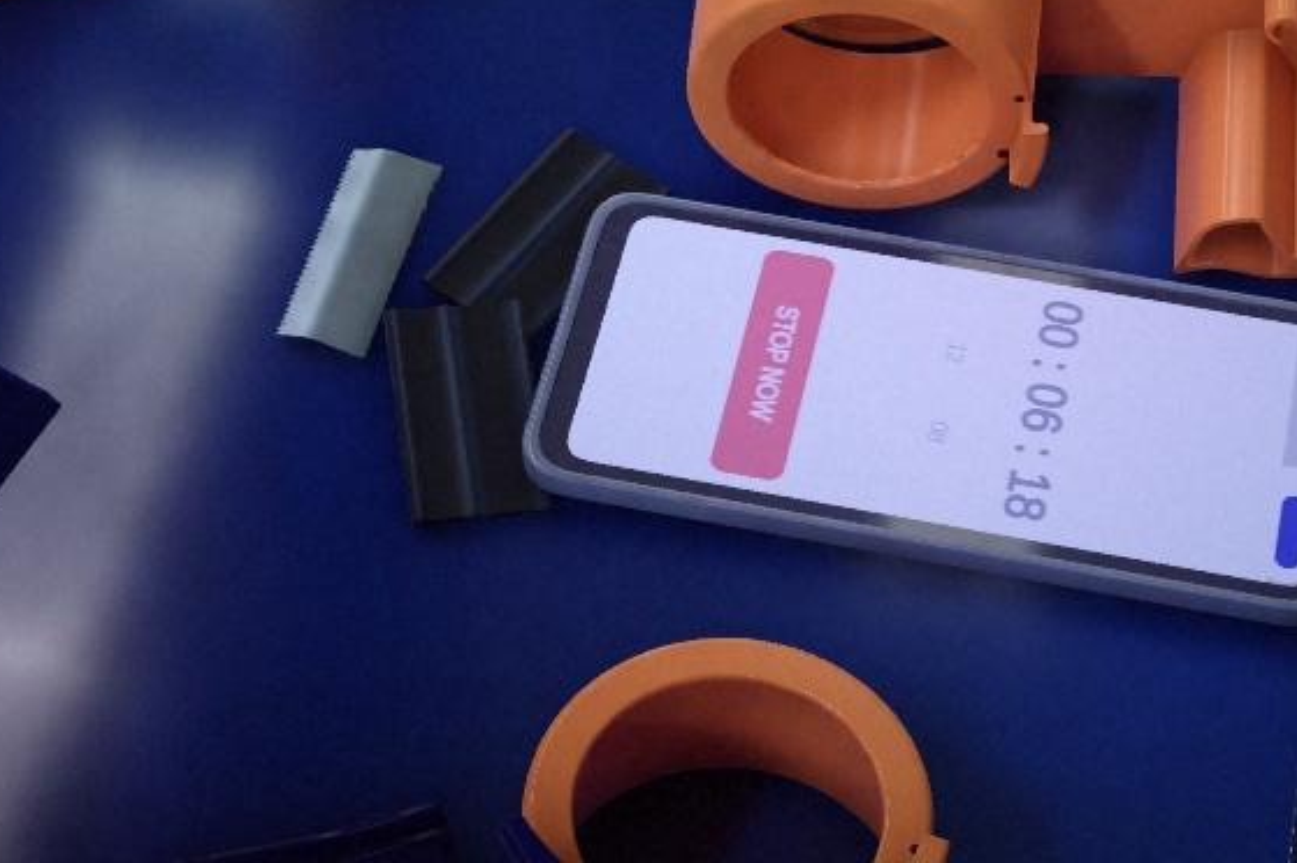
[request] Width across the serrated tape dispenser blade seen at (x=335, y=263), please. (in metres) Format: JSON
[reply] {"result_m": 0.020}
